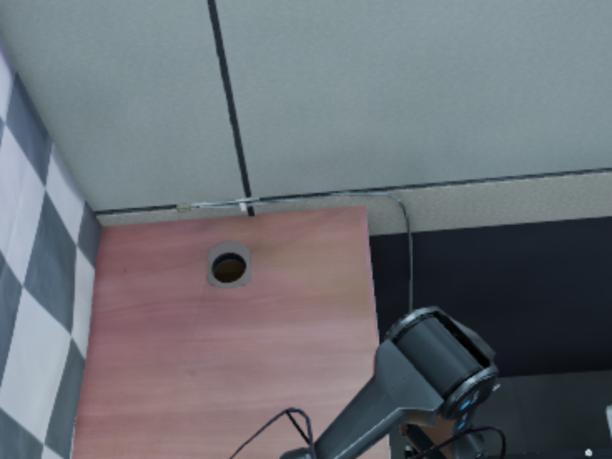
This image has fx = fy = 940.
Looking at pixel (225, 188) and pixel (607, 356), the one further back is pixel (607, 356).
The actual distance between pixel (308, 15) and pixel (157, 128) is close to 1.0 ft.
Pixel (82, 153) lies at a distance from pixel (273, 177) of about 1.0 ft.
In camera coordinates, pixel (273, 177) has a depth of 4.7 ft.
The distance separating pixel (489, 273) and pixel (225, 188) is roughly 1.8 ft.
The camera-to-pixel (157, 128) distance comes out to 4.4 ft.
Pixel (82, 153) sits 4.5 ft from the camera.
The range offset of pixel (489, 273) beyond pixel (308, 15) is 1.9 ft.
